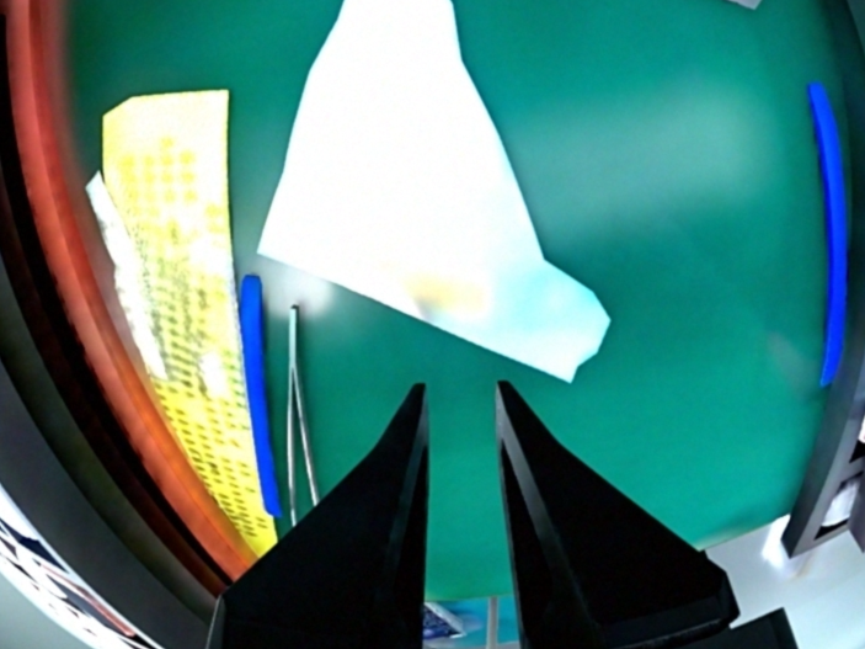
From the wrist camera view, is the long blue strip at (837, 233) on the gripper's left side? -> no
Along the approach direction, how far must the gripper still advance to reach the yellow sheet at (176, 203) in m? A rough figure will do. Just the number. -> 0.05
Which is closer to the end-of-arm tool, pixel (727, 245) or the metal tweezers? -> metal tweezers
